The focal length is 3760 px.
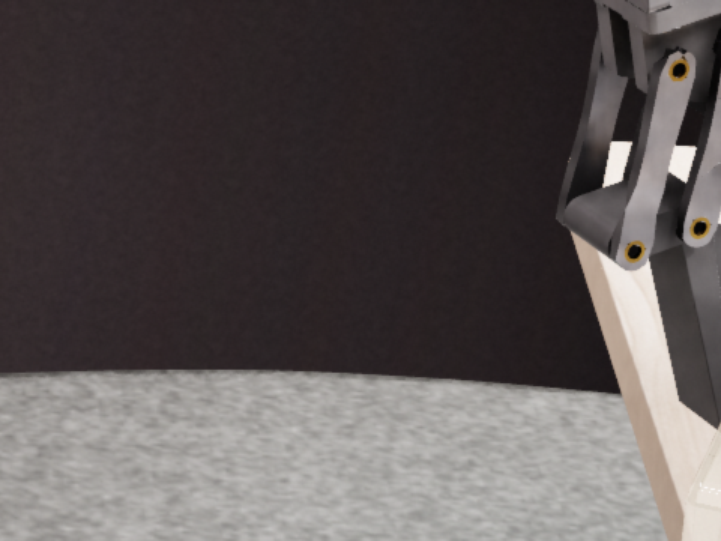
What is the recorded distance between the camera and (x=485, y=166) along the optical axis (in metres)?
2.385

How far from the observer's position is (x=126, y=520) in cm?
221.6

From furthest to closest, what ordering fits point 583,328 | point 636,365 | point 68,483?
point 583,328 > point 68,483 > point 636,365

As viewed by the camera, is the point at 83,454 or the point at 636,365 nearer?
the point at 636,365

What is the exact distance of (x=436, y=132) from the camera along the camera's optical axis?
237.1cm

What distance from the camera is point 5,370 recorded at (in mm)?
2352

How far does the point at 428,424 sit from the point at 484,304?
9.4cm

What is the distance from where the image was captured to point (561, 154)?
2387mm

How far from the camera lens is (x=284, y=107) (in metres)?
2.341

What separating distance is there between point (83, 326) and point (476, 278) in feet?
0.834

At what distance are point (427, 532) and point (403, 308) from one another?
0.205 metres

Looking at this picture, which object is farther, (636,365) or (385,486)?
(385,486)

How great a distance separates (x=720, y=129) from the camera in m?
0.953

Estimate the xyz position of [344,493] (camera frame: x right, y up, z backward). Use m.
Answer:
(-0.010, -0.135, -2.275)

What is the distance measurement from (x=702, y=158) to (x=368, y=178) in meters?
1.420

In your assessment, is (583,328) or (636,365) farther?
(583,328)

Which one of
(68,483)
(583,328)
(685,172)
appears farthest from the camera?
(583,328)

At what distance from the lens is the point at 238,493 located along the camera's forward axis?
7.414 feet

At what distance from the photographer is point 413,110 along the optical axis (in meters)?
2.362

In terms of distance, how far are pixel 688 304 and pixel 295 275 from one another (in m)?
1.409

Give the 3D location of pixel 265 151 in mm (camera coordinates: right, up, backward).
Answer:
(-60, 75, -2350)

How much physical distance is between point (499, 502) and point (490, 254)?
190 millimetres

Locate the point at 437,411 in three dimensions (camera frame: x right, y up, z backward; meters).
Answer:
(0.049, -0.089, -2.382)
